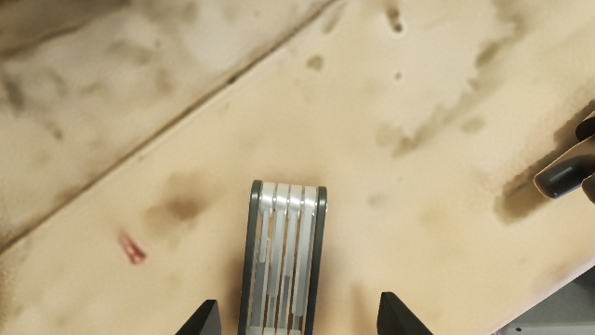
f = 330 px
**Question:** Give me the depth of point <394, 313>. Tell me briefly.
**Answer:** About 7.9 cm from the camera.

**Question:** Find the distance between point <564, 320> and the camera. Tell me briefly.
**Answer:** 66.6 cm from the camera.

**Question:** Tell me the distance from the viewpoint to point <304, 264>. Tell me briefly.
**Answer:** Approximately 11.9 cm.

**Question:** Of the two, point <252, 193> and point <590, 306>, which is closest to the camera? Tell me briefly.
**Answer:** Point <252, 193> is nearer the lens.

